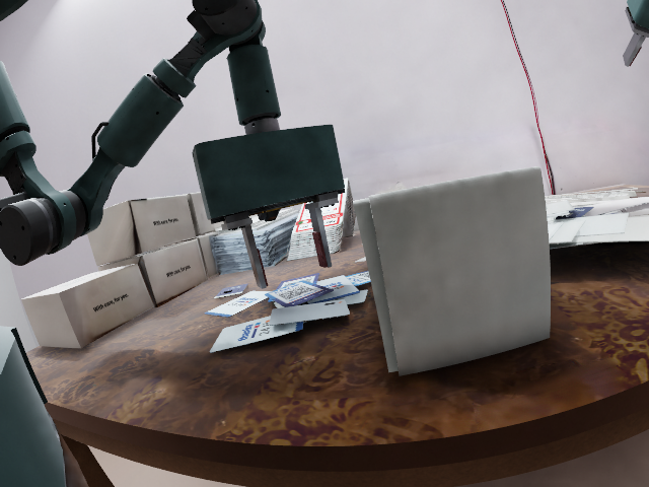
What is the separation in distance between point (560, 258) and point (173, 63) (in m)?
0.46

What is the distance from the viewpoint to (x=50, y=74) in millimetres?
1034

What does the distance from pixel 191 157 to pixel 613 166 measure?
4.164ft

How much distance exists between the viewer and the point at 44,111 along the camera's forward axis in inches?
42.25

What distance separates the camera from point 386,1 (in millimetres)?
744

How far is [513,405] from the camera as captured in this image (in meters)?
0.13

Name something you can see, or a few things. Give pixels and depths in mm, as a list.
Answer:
- white box (130, 236): 471 mm
- folded slab (480, 294): 170 mm
- white logo card (226, 310): 386 mm
- carton (67, 315): 320 mm
- code card (300, 296): 353 mm

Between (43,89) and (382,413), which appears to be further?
(43,89)

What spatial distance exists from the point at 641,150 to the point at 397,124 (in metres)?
0.78

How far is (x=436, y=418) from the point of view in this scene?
13.7 cm

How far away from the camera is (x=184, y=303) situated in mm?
479

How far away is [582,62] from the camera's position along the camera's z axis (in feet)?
2.14

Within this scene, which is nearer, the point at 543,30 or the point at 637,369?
the point at 637,369

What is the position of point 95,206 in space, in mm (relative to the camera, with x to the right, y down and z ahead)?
(-265, -43, 323)

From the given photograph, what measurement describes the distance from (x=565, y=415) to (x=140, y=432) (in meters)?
0.24

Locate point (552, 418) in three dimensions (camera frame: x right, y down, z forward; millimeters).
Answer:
(102, 79, 111)

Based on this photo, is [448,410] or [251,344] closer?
[448,410]

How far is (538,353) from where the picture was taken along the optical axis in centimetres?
15.9
